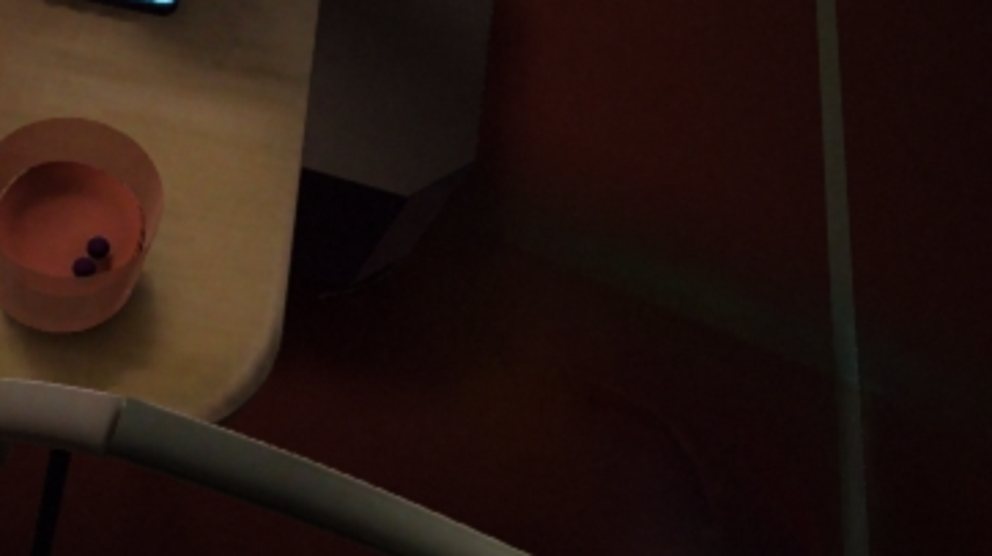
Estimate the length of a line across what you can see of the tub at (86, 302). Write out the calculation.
Actual size ~ 8.4 cm
Edges: (69, 118), (69, 331)
Size in pixels = 331 - 118 = 213 px
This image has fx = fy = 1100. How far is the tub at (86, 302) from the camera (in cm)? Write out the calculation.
Depth = focal length * actual size / size in pixels = 1100 * 8.4 / 213 = 43.4 cm
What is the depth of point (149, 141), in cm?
49.4
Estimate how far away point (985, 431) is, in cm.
144.0
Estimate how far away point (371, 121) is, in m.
1.060
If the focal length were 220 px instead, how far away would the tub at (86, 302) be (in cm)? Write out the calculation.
Depth = focal length * actual size / size in pixels = 220 * 8.4 / 213 = 8.7 cm
